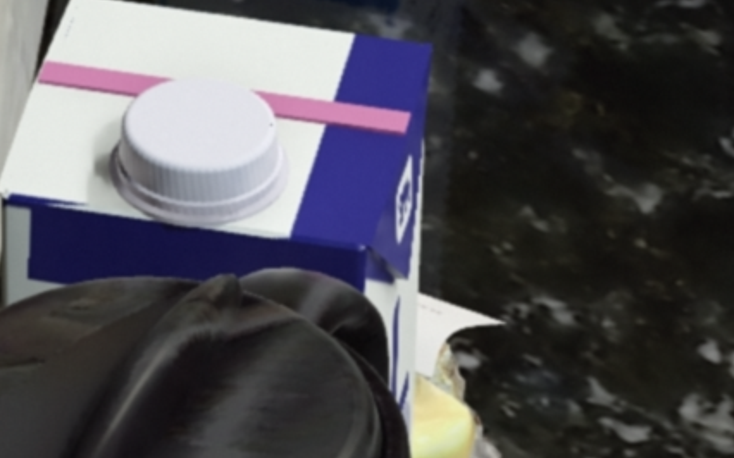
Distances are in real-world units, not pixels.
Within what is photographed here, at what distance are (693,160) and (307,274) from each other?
18.13 inches

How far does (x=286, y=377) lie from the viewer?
42.53 inches

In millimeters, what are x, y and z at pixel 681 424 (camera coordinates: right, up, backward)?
(81, -50, -1495)

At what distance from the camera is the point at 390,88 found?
1254mm

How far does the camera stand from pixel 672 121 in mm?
1609

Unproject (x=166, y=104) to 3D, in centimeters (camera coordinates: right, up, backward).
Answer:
(-4.2, 2.6, -122.6)

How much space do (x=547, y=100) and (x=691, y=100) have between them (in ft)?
0.133

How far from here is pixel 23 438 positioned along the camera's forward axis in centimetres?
106.2

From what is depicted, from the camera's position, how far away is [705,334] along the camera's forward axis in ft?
5.011

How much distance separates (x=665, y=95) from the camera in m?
1.620

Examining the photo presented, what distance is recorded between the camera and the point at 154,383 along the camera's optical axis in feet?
3.485

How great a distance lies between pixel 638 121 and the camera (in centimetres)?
160.8

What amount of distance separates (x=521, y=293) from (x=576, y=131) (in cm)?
7.9

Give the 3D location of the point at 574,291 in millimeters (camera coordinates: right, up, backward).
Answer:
(55, -17, -1541)

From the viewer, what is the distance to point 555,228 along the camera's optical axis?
156.5cm
